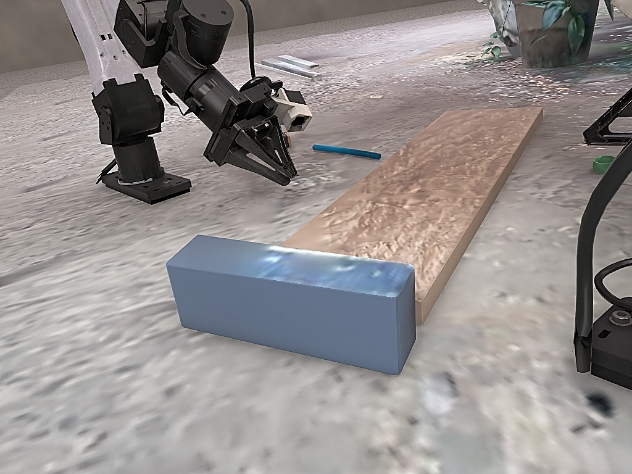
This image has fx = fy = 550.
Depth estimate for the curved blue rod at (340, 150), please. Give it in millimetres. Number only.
896
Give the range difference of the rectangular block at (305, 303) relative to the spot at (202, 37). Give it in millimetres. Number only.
-221
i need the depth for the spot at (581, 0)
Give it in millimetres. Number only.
1290
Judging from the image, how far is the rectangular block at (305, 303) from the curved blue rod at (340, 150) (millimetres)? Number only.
560
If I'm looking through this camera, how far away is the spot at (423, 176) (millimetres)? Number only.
664
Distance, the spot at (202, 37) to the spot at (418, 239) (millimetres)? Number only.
319
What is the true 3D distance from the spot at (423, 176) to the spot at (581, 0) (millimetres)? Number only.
931
